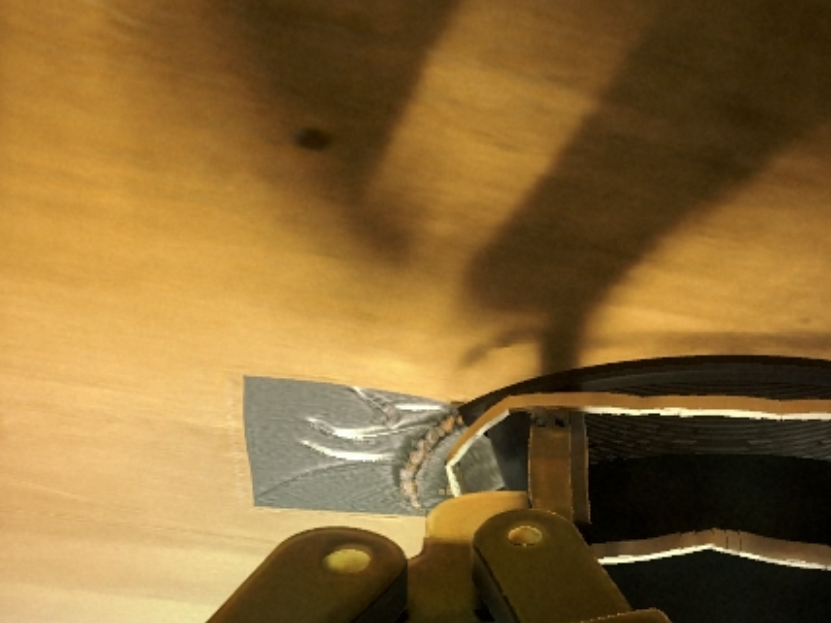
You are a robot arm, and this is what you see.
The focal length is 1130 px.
the spot at pixel <247, 542> distance from fingertips: 13.6cm
the spot at pixel <177, 431> depth along approach from fingertips: 2.6cm
TCP correction for the spot at pixel <51, 383>: 10.6cm left, then 0.5cm up
the spot at pixel <51, 383> distance to camera: 18.0cm
